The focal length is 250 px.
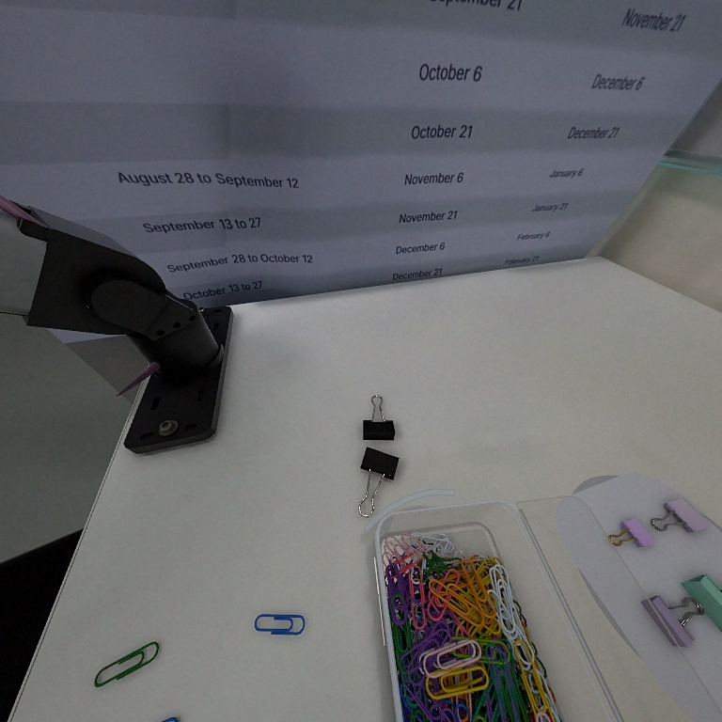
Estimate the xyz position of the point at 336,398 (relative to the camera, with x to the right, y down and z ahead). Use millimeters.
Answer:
(-26, 39, 267)

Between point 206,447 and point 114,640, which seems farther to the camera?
point 206,447

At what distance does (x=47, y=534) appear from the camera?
81.4cm

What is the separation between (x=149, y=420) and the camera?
229 mm

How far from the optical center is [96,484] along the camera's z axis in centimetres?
91.8

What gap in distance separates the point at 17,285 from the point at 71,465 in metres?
1.292

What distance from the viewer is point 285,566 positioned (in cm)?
17.1

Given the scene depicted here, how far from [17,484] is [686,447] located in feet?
5.648

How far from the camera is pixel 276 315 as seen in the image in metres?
0.365

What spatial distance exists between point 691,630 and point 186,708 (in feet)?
0.954

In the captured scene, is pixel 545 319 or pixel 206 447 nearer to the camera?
pixel 206 447

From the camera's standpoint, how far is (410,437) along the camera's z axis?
0.237 meters

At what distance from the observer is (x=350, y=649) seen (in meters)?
0.146

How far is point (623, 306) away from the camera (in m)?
0.392

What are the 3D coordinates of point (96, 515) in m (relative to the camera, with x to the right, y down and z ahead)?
(-0.198, 0.116, 0.190)

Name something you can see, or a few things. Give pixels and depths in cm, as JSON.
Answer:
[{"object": "clear plastic box", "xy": [549, 569], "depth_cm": 13.6}, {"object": "mint green binder clip", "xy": [713, 601], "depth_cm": 15.5}]

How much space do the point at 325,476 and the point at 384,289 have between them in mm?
305

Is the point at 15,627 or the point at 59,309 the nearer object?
the point at 59,309
